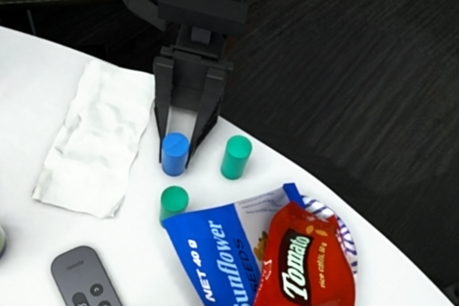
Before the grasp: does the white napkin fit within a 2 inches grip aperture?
nope
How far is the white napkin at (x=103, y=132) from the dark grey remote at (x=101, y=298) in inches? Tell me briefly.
Close to 7.9 inches.
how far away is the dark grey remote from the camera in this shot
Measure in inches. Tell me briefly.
About 22.4 inches from the camera.
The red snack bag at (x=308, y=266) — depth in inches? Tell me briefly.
About 21.0 inches from the camera.
